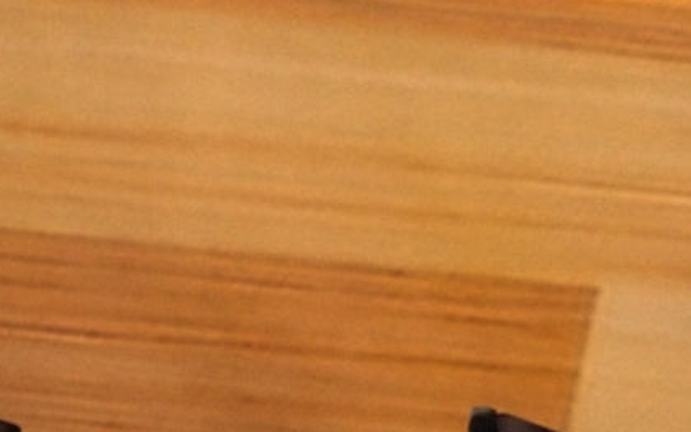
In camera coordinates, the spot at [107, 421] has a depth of 18cm.
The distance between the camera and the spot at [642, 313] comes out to 18cm.
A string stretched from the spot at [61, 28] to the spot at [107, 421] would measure 5cm.
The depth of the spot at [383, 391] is 19cm.
